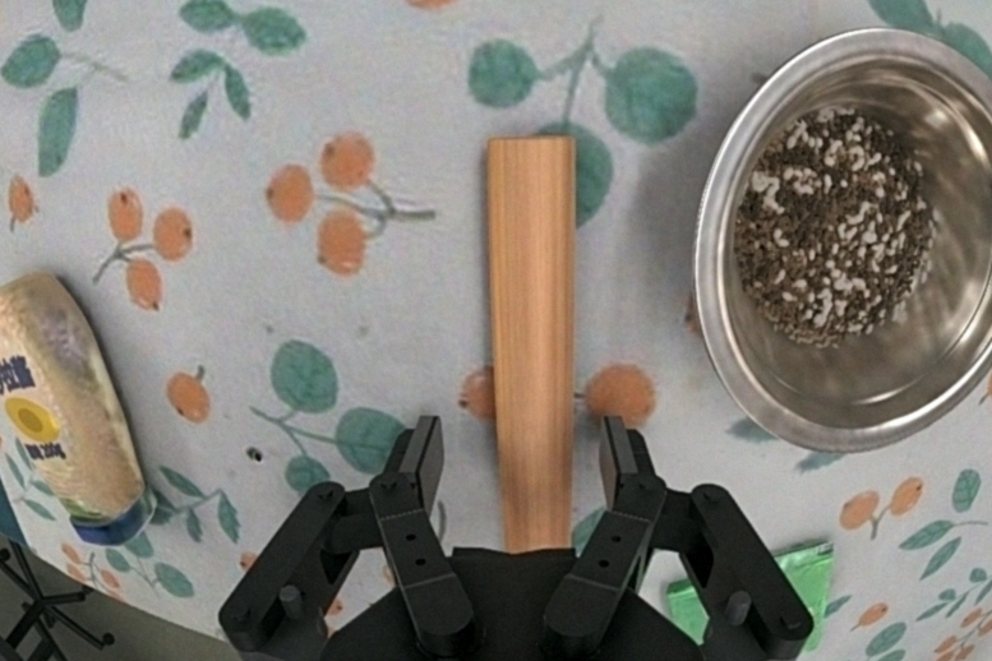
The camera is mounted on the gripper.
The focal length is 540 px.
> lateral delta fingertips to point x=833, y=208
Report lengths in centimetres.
right: 11.0
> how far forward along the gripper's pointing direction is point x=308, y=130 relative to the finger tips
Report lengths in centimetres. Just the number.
1.5
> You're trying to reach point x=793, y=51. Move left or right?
right
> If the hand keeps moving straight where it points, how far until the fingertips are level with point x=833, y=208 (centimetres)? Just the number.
0.9
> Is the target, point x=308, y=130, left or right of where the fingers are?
left
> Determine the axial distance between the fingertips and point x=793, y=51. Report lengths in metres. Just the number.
0.012
